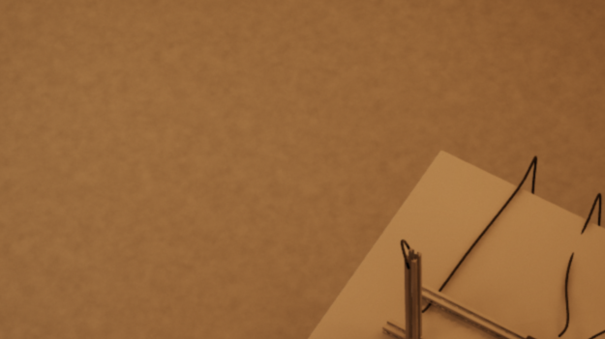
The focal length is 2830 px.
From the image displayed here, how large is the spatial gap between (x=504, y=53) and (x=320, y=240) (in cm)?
57.3

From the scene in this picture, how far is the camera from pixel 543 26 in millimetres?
5728

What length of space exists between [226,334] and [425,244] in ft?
2.524

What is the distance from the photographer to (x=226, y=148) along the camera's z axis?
559.3 centimetres

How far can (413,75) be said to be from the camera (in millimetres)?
5673

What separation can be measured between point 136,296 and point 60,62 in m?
0.586

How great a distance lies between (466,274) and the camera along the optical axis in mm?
4661

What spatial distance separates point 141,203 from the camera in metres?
5.529

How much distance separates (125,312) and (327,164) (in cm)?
50.9

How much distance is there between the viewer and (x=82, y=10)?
5.797 metres

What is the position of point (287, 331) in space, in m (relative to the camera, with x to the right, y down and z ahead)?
(-0.027, 0.308, 5.355)

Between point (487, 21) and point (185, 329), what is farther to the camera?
point (487, 21)

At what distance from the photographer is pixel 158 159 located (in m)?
5.584

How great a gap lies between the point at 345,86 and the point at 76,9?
23.12 inches

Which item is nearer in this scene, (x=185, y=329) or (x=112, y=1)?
(x=185, y=329)

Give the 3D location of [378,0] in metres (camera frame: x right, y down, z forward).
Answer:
(0.154, -0.346, 5.781)

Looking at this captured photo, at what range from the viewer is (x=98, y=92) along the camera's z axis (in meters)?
5.681

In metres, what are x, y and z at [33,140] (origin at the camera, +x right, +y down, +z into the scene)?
(-0.535, -0.058, 5.622)

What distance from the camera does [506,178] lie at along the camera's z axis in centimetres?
552.9

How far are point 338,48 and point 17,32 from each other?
65.7cm

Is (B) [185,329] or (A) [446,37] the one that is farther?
(A) [446,37]
